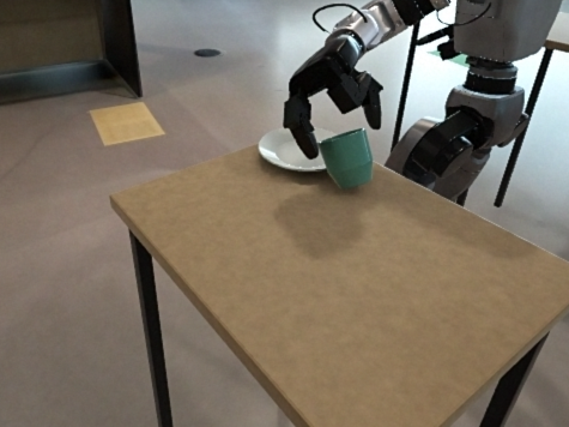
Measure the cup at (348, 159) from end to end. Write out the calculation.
Physical size ≈ 5.9 cm
Endpoints: (326, 167), (371, 152)
Size in pixels = √((371 − 326)² + (167 − 152)²) = 47 px
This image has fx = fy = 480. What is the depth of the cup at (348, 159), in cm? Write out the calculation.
Depth = focal length × physical size ÷ size in pixels = 480 × 5.9 ÷ 47 = 60.3 cm
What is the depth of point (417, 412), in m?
0.366
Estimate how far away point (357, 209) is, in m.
0.594
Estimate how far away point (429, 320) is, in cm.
44.2
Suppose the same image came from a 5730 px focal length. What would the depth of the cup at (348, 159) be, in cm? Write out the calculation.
Depth = focal length × physical size ÷ size in pixels = 5730 × 5.9 ÷ 47 = 719.3 cm
